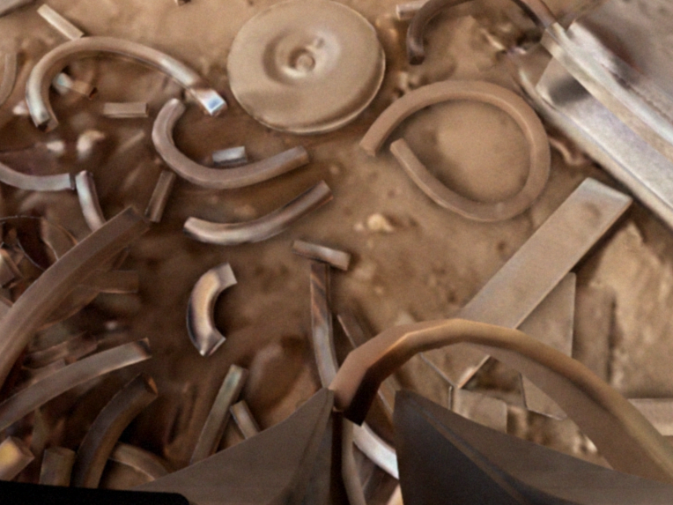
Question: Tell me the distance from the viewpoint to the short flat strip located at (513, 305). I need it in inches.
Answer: 9.6 inches

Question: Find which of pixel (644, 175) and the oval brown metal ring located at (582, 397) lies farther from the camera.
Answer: pixel (644, 175)

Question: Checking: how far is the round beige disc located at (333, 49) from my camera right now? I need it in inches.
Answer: 11.8 inches

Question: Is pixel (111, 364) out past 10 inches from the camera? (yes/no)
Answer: no

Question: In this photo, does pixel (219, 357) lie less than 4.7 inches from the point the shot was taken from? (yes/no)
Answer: no

